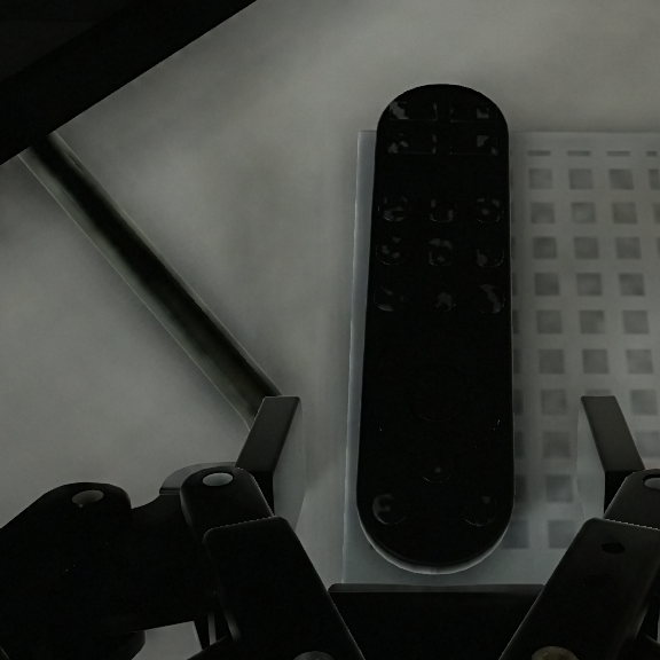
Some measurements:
Estimate depth: the black remote. Roughly is fine.
Answer:
23 centimetres.
I'd like to know the vertical offset, gripper frame, from my fingers' line to the black remote. Roughly is fine.
Answer:
Up 2 centimetres.
Should the TCP slide left or right to align with point 167,416?
Answer:
Left.
How far does the hand need to go straight ahead to be even with point 258,353? Roughly is fine.
Answer:
6 centimetres.
Left of the end effector or right of it, where's point 258,353?
Answer:
Left.
Going 3 centimetres along the direction the fingers point: short of point 167,416 still?
Answer:
Yes.
